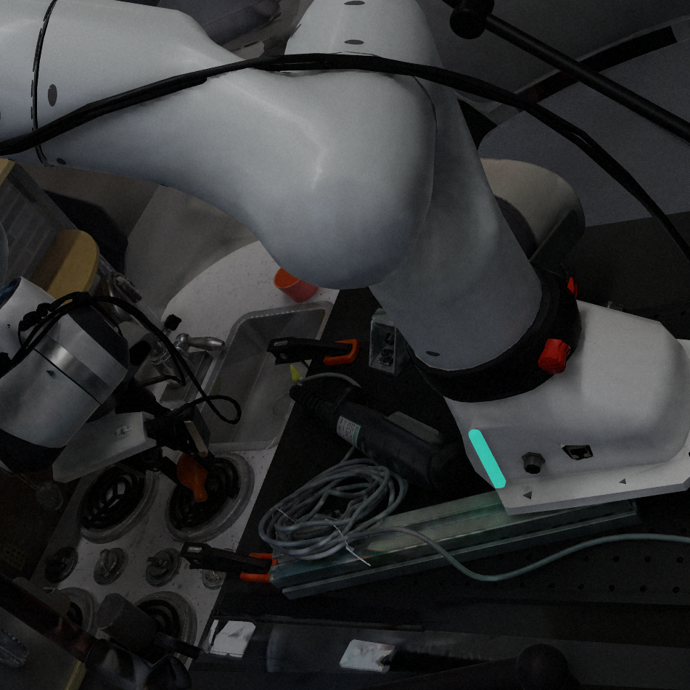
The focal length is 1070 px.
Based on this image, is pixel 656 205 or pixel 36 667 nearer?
pixel 656 205

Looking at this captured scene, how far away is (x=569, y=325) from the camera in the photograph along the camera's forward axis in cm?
78.3

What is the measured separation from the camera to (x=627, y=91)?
1.05m

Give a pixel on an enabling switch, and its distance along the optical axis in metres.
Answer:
[356, 424], 1.041 metres

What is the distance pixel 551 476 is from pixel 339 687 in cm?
25.9

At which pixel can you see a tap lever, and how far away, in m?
[184, 340], 1.558 m

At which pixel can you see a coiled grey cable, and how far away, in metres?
(321, 488), 1.047 metres

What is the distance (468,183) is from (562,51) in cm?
106.9

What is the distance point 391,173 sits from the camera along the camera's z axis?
2.011 ft

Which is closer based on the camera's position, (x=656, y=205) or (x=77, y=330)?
(x=656, y=205)

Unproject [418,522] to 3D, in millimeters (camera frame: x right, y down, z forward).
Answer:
(63, 152, 919)

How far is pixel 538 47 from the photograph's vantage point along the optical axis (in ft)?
3.55

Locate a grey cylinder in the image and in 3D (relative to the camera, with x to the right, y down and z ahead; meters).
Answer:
[130, 619], at (-0.244, 0.313, 1.222)

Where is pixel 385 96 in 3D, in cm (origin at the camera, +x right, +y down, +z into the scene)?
(2.4, -14.9, 64.4)

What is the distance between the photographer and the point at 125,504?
4.715 feet

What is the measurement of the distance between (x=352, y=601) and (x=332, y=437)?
0.19 m

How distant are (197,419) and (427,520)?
44.5 centimetres

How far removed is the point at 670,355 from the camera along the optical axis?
32.13 inches

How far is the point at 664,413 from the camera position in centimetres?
79.4

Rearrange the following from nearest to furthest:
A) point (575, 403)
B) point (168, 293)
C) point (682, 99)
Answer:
1. point (575, 403)
2. point (682, 99)
3. point (168, 293)

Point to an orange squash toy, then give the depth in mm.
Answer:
[195,481], 1328 mm

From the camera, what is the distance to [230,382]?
1561 mm
